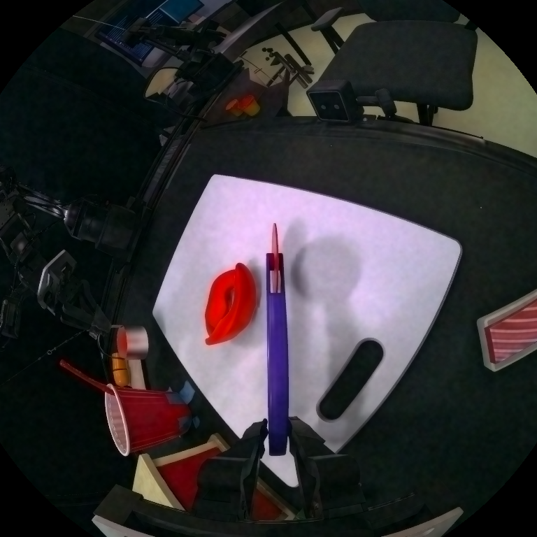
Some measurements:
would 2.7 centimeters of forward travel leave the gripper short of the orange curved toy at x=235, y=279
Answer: Yes
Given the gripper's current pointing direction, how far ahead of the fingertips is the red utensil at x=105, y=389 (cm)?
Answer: 5.7
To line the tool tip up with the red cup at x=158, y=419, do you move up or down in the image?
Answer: down
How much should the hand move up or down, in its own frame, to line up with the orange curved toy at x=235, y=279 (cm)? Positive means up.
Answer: +11.1
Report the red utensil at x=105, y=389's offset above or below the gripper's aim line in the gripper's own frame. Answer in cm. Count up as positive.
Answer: -2.9
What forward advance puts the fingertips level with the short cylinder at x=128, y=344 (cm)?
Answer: 11.7
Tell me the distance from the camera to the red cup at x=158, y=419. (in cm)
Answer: 20.5
